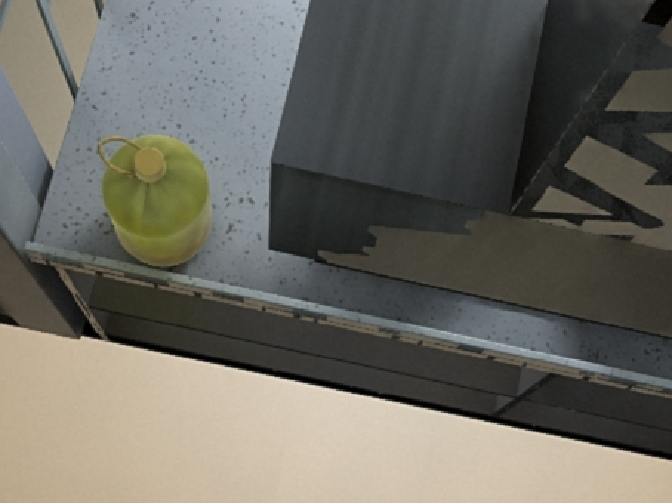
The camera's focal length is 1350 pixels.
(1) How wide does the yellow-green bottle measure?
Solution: It measures about 0.16m.
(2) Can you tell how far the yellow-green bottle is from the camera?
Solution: 2.10m, roughly.
